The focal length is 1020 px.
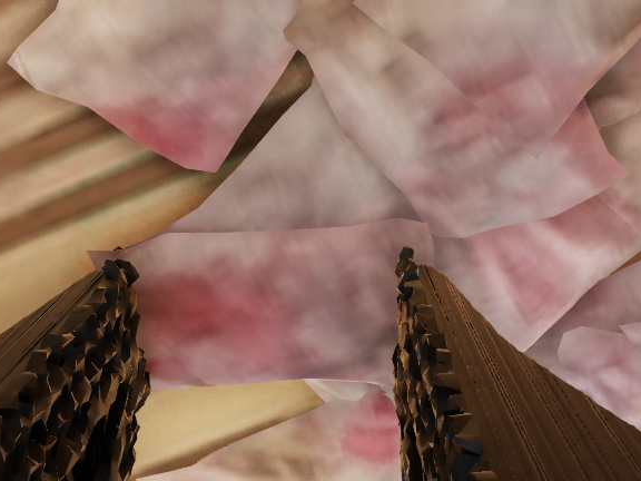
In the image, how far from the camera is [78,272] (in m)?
0.14

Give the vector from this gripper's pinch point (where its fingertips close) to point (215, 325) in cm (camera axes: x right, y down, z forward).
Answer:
(-0.7, 0.3, -0.6)

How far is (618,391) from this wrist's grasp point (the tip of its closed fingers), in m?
0.05

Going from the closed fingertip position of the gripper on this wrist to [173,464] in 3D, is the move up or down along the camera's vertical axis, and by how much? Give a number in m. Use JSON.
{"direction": "down", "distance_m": 0.029}

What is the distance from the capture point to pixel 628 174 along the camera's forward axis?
12.0 cm

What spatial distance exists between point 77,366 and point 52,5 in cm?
4.5

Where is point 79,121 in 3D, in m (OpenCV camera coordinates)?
(-0.031, -0.015, 0.131)

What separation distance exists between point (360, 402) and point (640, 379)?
4.2 centimetres

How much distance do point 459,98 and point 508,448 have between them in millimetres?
50

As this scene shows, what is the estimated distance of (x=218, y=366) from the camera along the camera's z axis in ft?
0.44

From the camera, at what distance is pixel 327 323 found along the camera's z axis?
0.13 m

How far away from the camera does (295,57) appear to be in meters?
0.13

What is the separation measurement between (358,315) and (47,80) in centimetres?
4.8

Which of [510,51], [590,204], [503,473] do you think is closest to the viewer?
[503,473]

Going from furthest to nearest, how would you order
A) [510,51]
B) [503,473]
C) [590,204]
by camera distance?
1. [590,204]
2. [510,51]
3. [503,473]

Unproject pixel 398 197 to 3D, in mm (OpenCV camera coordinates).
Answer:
(10, -5, 128)

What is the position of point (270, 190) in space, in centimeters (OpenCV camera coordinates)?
(-0.6, -0.6, 12.5)

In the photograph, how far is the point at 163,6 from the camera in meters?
0.11

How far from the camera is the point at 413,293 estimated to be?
114 millimetres

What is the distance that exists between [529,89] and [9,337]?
0.06 metres

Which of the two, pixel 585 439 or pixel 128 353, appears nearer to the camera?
pixel 585 439

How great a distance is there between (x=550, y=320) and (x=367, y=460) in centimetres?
4.0

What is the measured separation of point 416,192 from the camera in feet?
0.41

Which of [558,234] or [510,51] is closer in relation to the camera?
[510,51]

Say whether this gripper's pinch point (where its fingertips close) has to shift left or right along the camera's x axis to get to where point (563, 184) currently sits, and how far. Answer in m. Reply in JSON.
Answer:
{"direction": "right", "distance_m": 0.036}

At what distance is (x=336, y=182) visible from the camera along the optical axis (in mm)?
125
